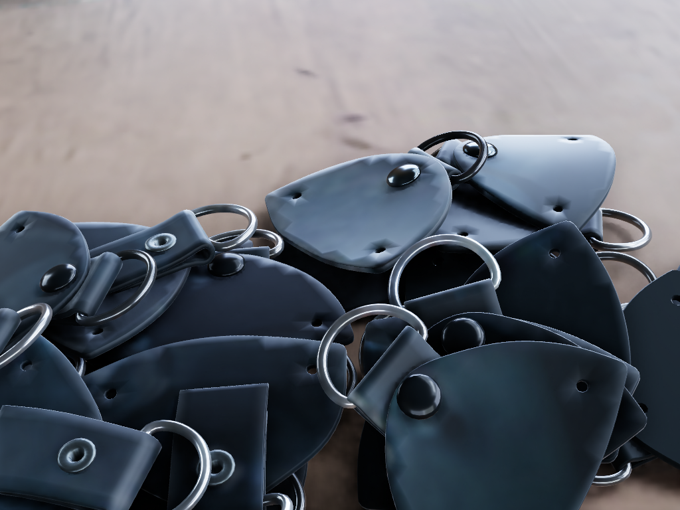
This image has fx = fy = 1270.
The camera is separated from the spot at pixel (240, 114) by 334 mm.
Measured from the camera, the spot at pixel (629, 134) sits behind the riveted leather fob at (471, 441) by 99 mm.
From the riveted leather fob at (471, 441) to the spot at pixel (530, 147) it is 103 mm.
Taking the spot at pixel (231, 505) as the reference, the spot at pixel (325, 176) is farther away by 82 mm.
Relative to the camera, the spot at pixel (400, 400) sits at a depth of 221 mm.
The depth of the spot at pixel (530, 147) is 304 mm.
The camera sees the spot at pixel (147, 441) at a depth of 222 mm.
